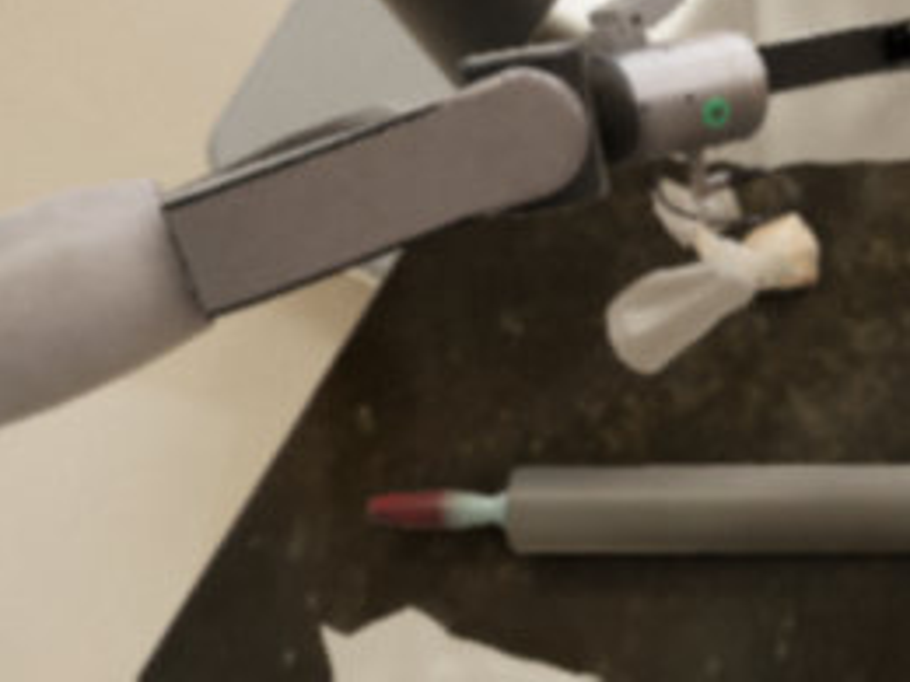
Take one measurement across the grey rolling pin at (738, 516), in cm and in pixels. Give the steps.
Actual size ≈ 5.1 cm
Edge pixels: (738, 465), (738, 552)
Size in pixels = 552 - 465 = 87 px
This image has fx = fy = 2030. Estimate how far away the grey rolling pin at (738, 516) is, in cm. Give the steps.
Distance from the camera = focal length · actual size / size in pixels = 2030 · 5.1 / 87 = 119.0 cm
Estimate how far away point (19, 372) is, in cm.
87.9
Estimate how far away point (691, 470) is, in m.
1.202
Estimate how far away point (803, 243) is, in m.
1.255
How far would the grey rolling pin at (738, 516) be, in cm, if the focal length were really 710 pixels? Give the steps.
Distance from the camera = focal length · actual size / size in pixels = 710 · 5.1 / 87 = 41.6 cm
